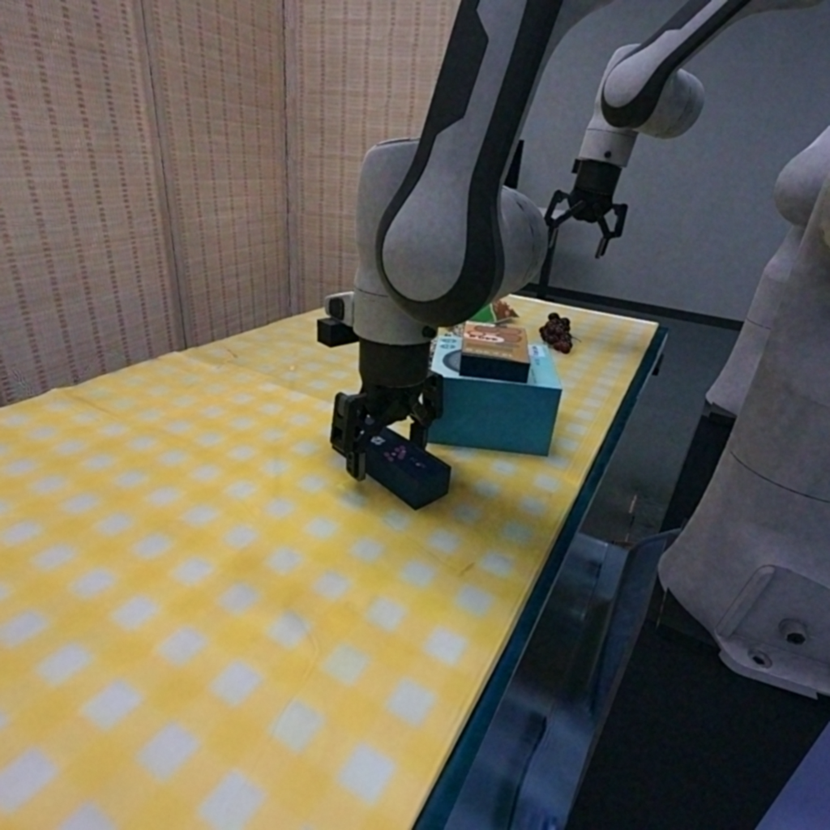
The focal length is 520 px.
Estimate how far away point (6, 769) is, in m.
0.31
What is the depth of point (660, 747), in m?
0.49
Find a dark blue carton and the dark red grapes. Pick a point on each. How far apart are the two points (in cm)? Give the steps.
Dark blue carton: at (401, 467), depth ≈ 56.2 cm
Dark red grapes: at (552, 328), depth ≈ 106.6 cm
Difference across the image ≈ 37.5 cm
Depth difference = 106.6 − 56.2 = 50.4 cm
Distance = √(difference across the image² + depth difference²) = √(37.5² + 50.4²) = 62.8 cm
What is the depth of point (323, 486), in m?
0.58
